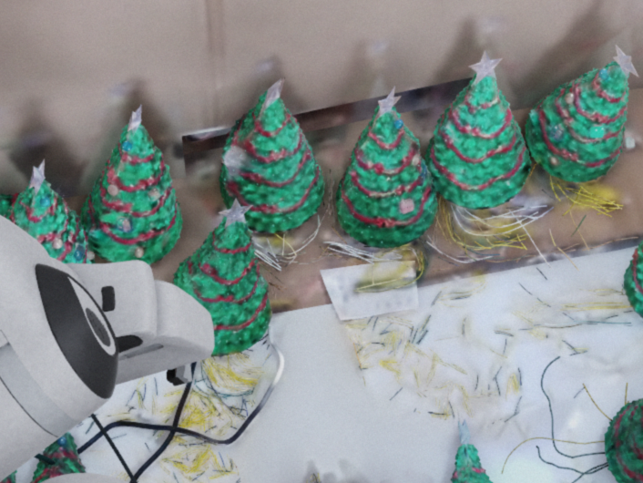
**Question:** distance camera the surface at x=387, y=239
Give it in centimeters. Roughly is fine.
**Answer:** 223 cm

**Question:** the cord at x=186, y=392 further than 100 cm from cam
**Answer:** yes

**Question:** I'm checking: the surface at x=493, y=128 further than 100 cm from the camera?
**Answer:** yes

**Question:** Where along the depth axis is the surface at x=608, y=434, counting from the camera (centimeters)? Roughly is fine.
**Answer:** 214 cm

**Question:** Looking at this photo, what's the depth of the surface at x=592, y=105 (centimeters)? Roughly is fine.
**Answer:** 218 cm

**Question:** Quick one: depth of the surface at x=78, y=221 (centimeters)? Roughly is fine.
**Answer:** 217 cm

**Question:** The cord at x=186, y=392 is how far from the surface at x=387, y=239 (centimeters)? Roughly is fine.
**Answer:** 25 cm

